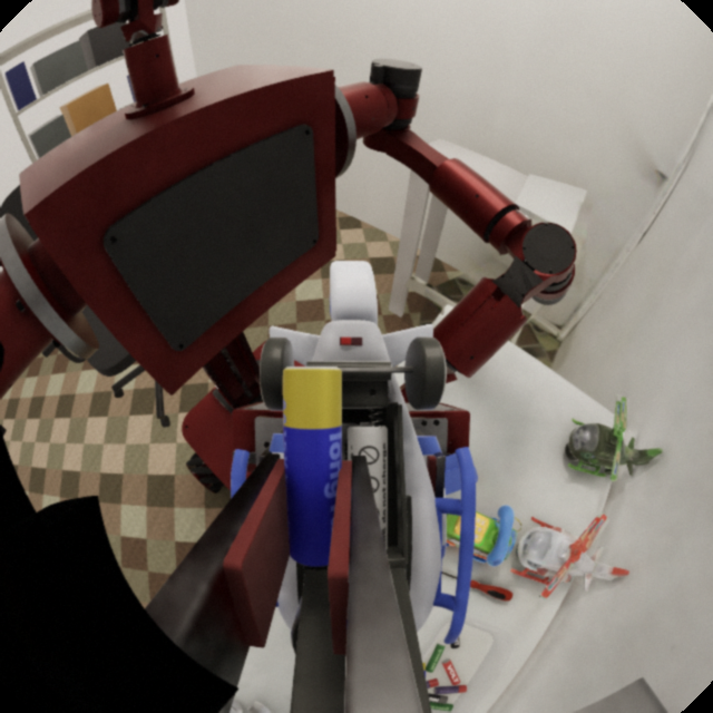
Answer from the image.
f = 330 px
Q1. How far from the spot at (383,277) is the blue battery at (310,466)?
(A) 125 cm
(B) 281 cm
(C) 188 cm
A1. C

Q2. Could you check which is nearer to the camera, the blue toy handset at (501,552) or the blue battery at (310,466)?
(A) the blue toy handset
(B) the blue battery
A2. B

Q3. depth of the green toy helicopter at (591,446)
(A) 11 cm
(B) 18 cm
(C) 44 cm
(D) 28 cm
A3. C

